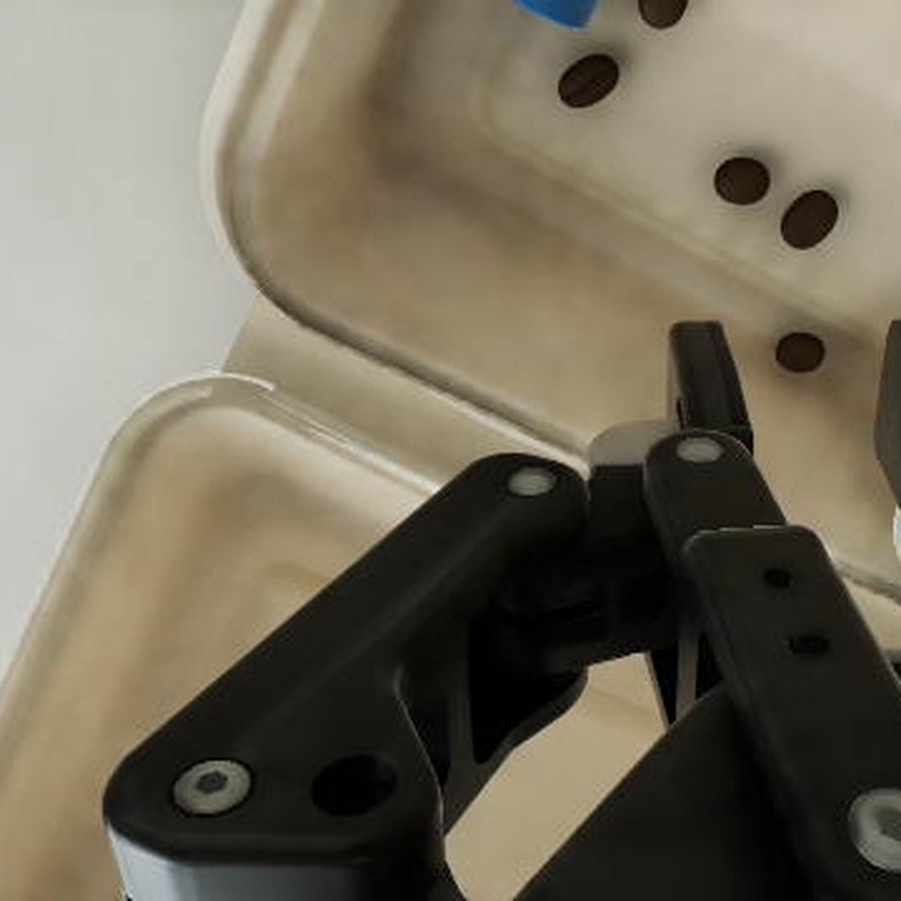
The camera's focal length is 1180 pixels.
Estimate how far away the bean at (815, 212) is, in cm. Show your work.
Real span: about 1.2 cm
Endpoints: (786, 242), (833, 195)
Apparent span = sqrt((833 - 786)^2 + (242 - 195)^2) = 66 px
Distance = focal length * real span / apparent span = 1180 * 1.2 / 66 = 21.5 cm
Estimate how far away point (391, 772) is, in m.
0.085
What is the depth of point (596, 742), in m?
0.248
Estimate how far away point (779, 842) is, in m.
0.081
